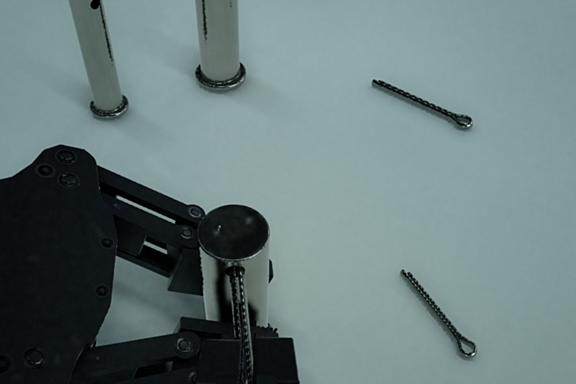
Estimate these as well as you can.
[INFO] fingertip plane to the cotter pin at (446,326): 7 cm
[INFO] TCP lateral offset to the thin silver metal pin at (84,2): 7 cm left
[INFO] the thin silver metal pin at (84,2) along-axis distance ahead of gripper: 13 cm
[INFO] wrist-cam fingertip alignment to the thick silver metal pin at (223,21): 1 cm left; 7 cm up
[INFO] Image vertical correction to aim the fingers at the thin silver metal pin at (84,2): up
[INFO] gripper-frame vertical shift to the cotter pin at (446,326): 3 cm down
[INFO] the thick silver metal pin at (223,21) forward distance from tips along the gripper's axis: 16 cm
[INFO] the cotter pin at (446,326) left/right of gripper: right
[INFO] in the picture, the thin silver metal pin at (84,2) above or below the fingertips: above
